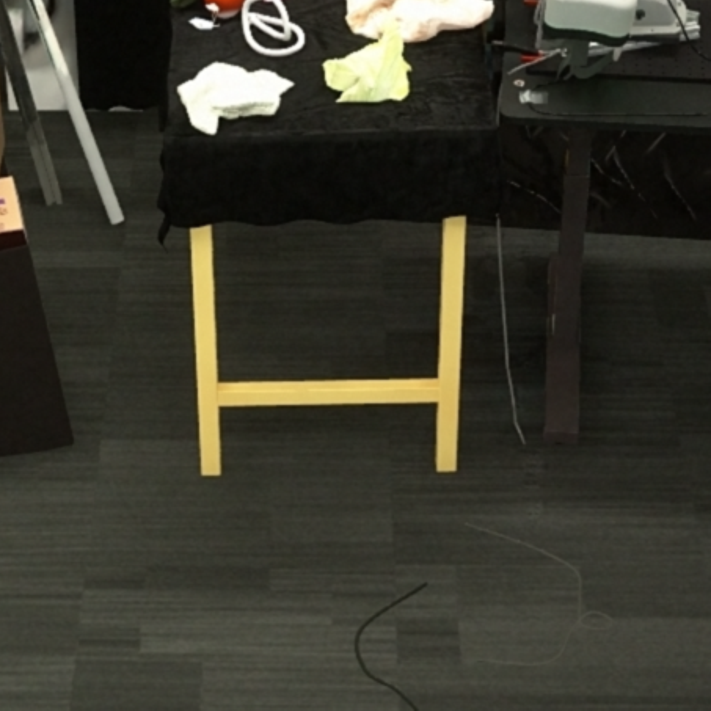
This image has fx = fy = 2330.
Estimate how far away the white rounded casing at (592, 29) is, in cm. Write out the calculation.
Real size ≈ 17.0 cm
Opposite edges: (539, 22), (629, 35)
Size in pixels = sqrt((629 - 539)^2 + (35 - 22)^2) = 91 px
Depth = focal length * real size / size in pixels = 2330 * 17.0 / 91 = 435.3 cm
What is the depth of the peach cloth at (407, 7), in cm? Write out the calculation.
Real size ≈ 28.8 cm
Opposite edges: (346, 7), (494, 7)
Size in pixels = 494 - 346 = 148 px
Depth = focal length * real size / size in pixels = 2330 * 28.8 / 148 = 453.4 cm
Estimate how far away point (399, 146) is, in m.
4.291
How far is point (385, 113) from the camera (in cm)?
432.3
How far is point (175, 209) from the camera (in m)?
4.354
